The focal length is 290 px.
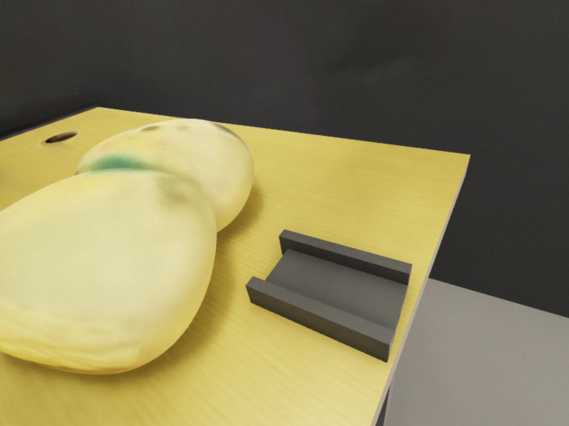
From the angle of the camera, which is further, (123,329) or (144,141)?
(144,141)

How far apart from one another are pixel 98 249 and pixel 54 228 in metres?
0.024

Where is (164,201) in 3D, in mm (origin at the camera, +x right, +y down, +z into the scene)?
(-63, -6, 151)

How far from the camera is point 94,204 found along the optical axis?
0.137 metres

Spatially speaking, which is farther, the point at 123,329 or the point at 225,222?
the point at 225,222

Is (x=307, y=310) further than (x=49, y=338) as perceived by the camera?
Yes

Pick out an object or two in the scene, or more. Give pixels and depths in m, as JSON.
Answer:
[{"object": "yellow plush toy", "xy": [44, 266], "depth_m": 0.114}]

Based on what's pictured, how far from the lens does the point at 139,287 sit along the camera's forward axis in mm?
120

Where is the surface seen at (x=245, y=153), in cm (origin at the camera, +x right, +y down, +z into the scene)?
(-3.1, -4.8, 23.0)

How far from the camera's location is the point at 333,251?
18.7cm

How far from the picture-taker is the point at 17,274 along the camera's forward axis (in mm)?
113

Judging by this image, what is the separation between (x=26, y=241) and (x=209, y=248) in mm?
77

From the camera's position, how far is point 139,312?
0.392 feet

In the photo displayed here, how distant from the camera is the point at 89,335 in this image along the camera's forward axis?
4.65 inches

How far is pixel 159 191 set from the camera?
0.513ft

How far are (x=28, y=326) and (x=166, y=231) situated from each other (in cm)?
6.4

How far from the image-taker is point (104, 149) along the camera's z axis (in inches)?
7.57

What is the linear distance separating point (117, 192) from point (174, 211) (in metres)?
0.030
